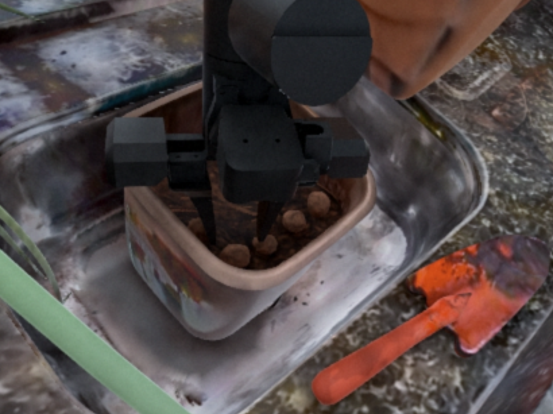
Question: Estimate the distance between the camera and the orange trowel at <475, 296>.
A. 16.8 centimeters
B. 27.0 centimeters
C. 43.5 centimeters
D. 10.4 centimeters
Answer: C

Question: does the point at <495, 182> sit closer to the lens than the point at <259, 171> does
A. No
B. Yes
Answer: A

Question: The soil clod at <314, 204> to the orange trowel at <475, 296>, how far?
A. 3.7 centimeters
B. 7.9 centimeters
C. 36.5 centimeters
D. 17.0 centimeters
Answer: D

